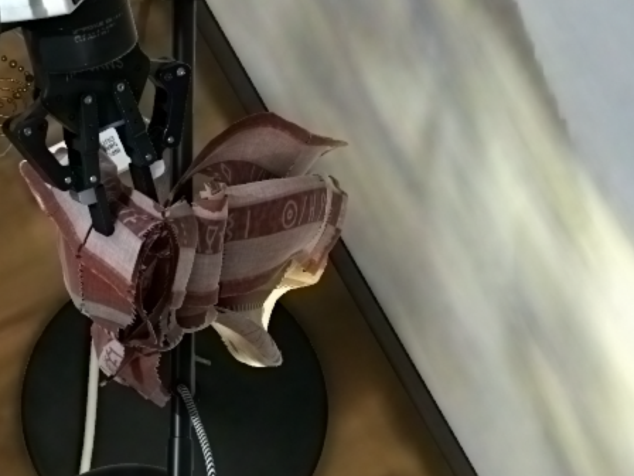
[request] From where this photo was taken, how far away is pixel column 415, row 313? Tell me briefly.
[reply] Its depth is about 568 cm.
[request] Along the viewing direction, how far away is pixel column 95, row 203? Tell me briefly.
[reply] Looks like 448 cm.
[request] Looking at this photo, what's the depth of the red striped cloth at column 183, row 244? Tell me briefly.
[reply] Around 446 cm.
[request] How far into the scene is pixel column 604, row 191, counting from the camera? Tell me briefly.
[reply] Around 485 cm.
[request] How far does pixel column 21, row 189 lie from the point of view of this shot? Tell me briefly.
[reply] 591 cm or so.
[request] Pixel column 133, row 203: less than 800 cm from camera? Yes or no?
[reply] Yes.
